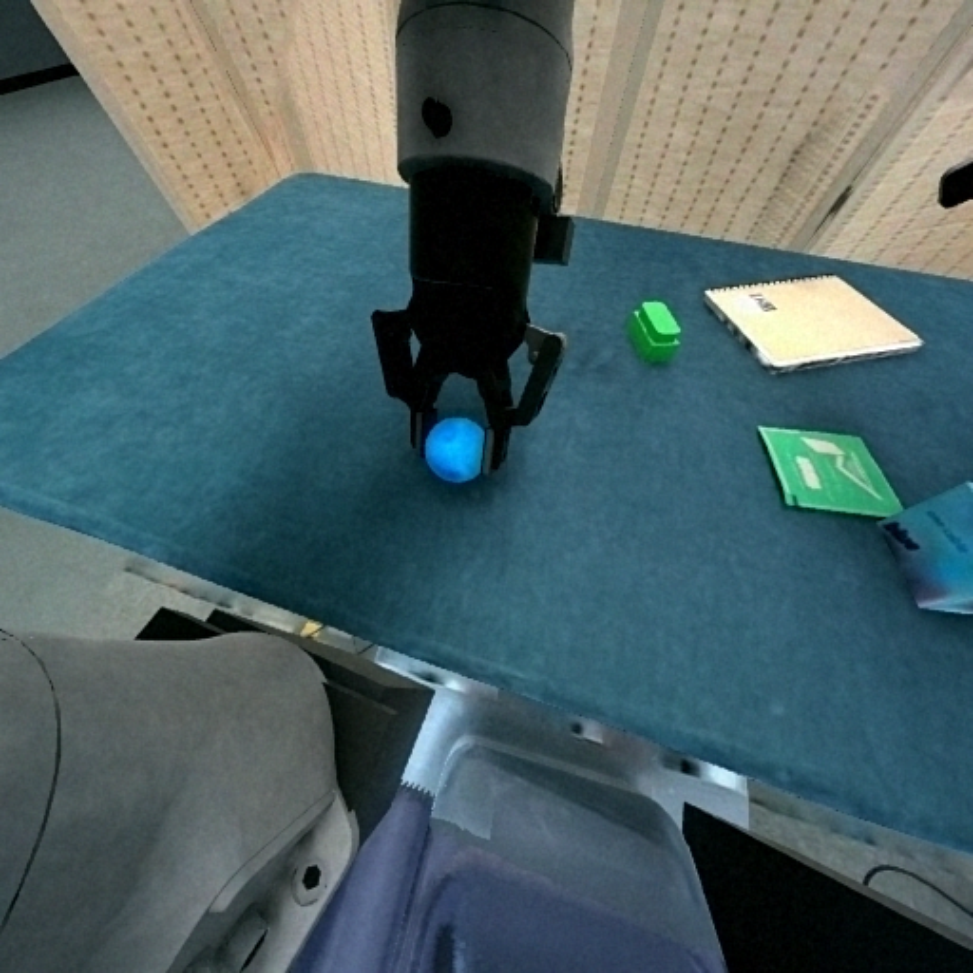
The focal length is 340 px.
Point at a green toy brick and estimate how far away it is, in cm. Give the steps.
Position in the image: (652, 327)
Edge pixels: (642, 307), (669, 360)
Size in the image = √((669 - 642)² + (360 - 307)²) = 59 px
Physical size ≈ 6.9 cm
Depth = focal length × physical size / size in the image = 340 × 6.9 / 59 = 39.8 cm
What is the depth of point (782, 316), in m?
0.434
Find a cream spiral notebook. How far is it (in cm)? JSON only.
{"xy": [806, 329], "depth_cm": 42.1}
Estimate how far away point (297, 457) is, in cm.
31.7
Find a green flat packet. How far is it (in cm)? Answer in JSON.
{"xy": [846, 462], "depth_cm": 32.0}
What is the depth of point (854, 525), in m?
0.296
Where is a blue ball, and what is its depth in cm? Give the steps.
Position in the image: (464, 455)
Edge pixels: (455, 418), (455, 482)
Size in the image = 482 - 418 = 64 px
Physical size ≈ 4.8 cm
Depth = focal length × physical size / size in the image = 340 × 4.8 / 64 = 25.5 cm
